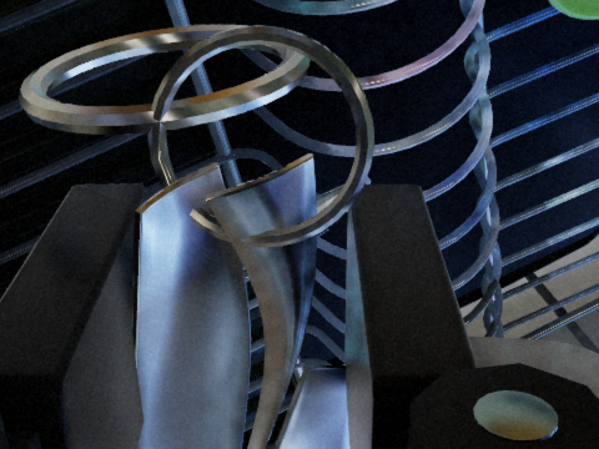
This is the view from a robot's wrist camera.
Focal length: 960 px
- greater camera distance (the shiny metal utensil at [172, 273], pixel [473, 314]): pixel [473, 314]
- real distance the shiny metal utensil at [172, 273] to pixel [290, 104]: 0.274 m
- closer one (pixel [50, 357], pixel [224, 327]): pixel [50, 357]
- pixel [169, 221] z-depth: 0.083 m
